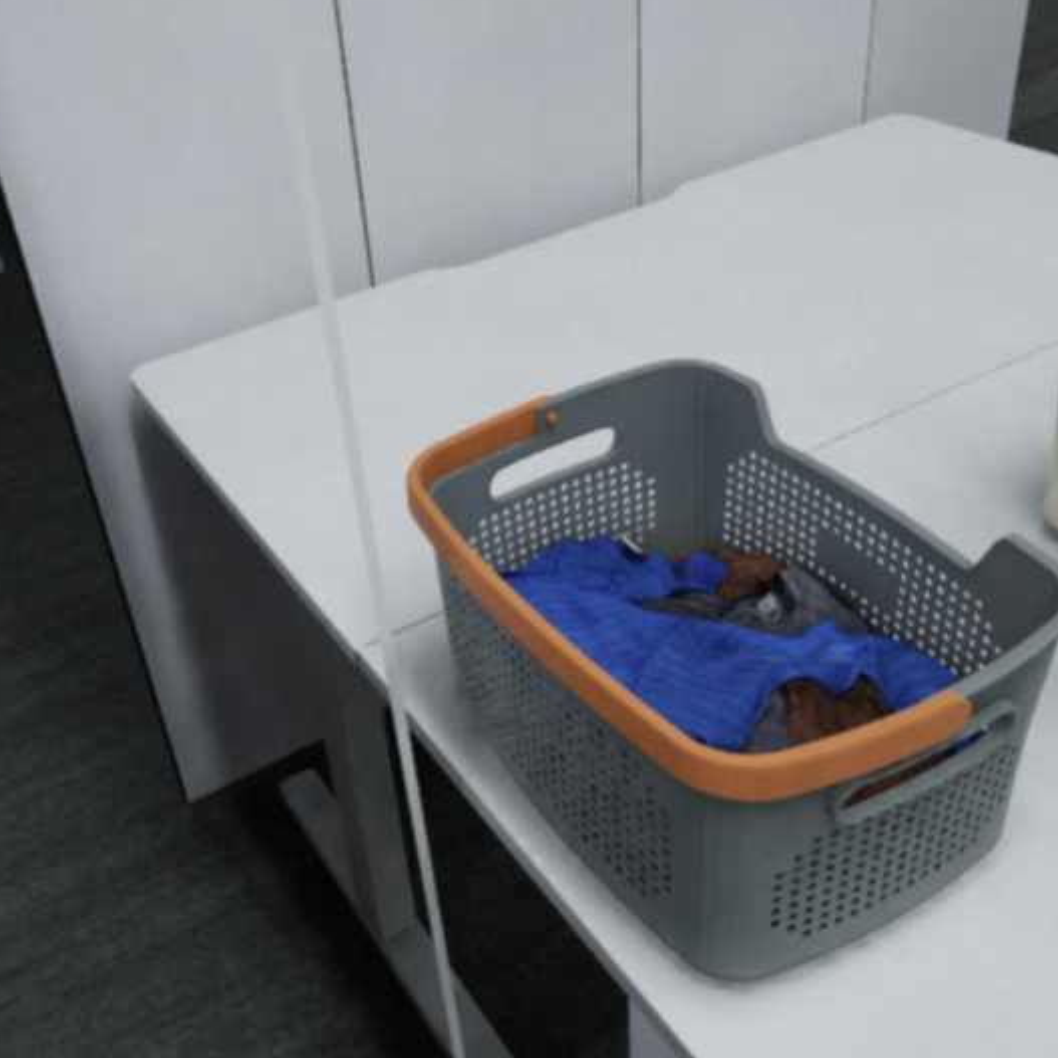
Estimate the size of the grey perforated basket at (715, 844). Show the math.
Real size ≈ 40.7 cm
Edges: (407, 489), (1001, 836)
Size in the image = √((1001 − 407)² + (836 − 489)²) = 688 px
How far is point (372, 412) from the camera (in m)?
1.316
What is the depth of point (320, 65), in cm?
144.5
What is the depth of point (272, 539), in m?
1.149
